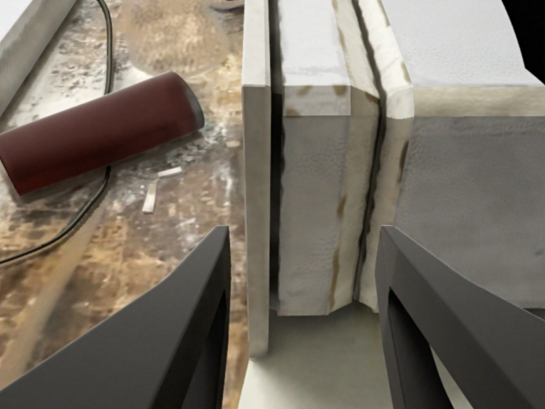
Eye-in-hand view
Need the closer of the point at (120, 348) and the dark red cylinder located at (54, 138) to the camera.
point at (120, 348)

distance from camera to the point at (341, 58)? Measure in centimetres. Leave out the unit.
17.5

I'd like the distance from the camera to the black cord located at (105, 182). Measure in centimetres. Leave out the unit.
30.2

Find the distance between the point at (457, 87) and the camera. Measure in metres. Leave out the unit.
0.167

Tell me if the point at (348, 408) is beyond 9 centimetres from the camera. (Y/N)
Y

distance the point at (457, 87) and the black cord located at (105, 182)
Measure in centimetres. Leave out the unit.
19.7

